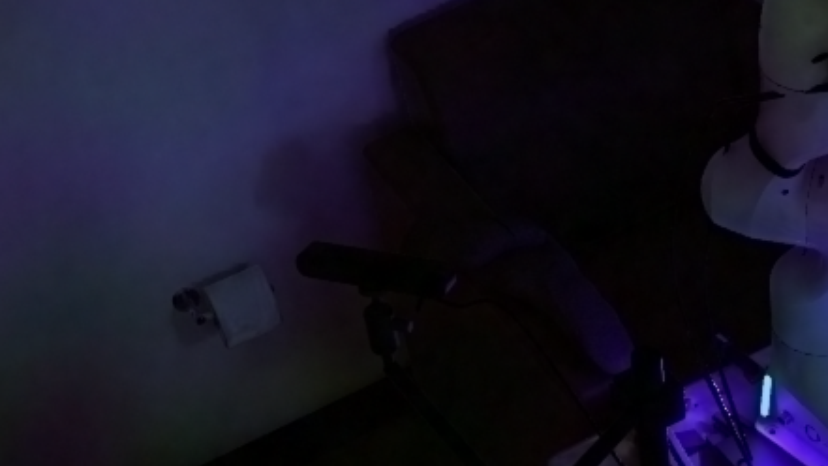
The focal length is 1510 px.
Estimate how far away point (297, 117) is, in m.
2.60
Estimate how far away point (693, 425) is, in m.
1.92
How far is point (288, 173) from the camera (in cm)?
265.3
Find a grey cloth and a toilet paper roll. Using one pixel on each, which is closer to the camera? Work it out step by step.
Grey cloth: pixel (532, 273), depth: about 220.9 cm
Toilet paper roll: pixel (243, 320), depth: about 260.1 cm
Depths: 220.9 < 260.1
Closer: grey cloth
